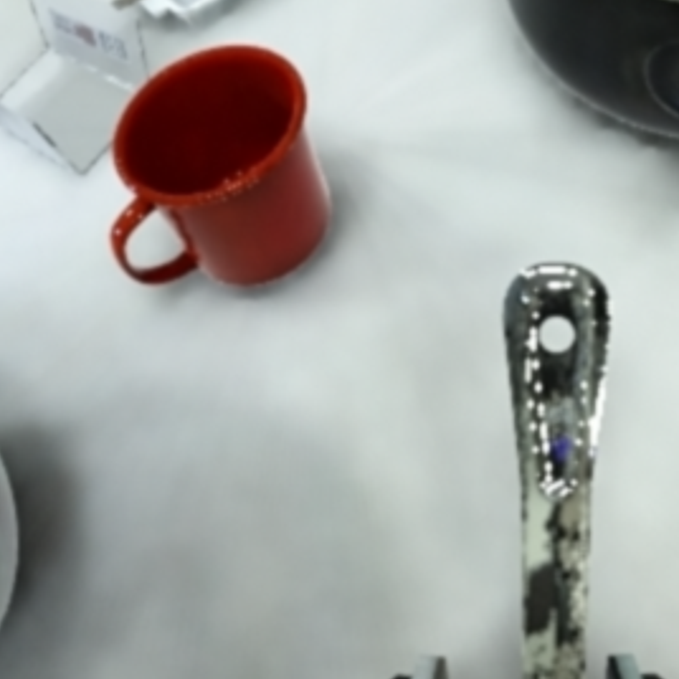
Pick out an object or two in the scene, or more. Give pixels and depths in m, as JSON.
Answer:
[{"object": "clear box", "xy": [44, 57], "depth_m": 0.480}, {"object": "black pot", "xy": [647, 49], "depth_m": 0.270}, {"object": "large silver spoon", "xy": [553, 487], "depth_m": 0.185}, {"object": "red cup", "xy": [216, 125], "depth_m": 0.351}]

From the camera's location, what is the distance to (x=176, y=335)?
35.0 cm

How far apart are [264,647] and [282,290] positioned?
0.166 m

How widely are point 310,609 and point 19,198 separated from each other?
0.301 metres

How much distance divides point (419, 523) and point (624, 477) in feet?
0.281

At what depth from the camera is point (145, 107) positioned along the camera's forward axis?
0.314 meters

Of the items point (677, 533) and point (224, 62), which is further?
point (224, 62)

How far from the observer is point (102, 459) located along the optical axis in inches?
13.03

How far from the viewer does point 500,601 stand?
0.870ft

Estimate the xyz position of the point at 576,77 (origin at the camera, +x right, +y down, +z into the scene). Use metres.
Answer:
(0.116, -0.130, 0.320)

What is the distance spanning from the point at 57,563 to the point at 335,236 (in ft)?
0.699

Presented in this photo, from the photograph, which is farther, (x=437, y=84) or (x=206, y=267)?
(x=437, y=84)

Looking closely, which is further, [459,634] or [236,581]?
[236,581]

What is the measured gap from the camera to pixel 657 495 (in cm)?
26.5

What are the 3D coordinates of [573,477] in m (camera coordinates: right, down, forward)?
(0.061, 0.039, 0.183)

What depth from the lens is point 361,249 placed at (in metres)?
0.347

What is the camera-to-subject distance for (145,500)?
318mm

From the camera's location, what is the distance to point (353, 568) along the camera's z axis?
11.21 inches
